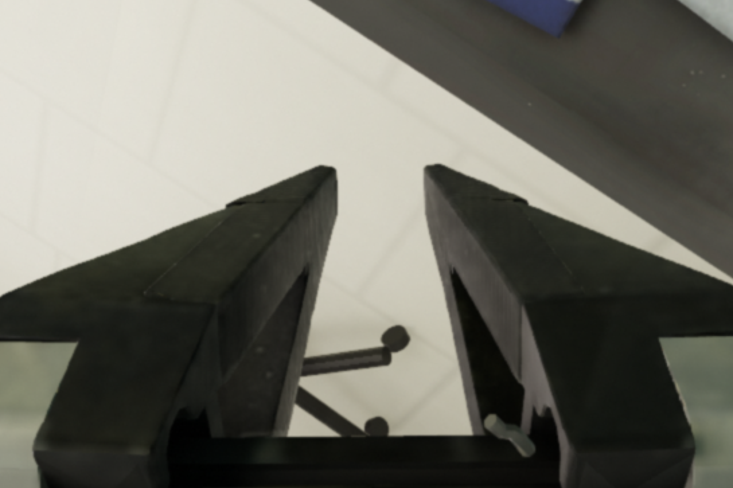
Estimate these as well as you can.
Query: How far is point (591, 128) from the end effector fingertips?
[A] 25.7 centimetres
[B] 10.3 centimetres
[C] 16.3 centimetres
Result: [A] 25.7 centimetres
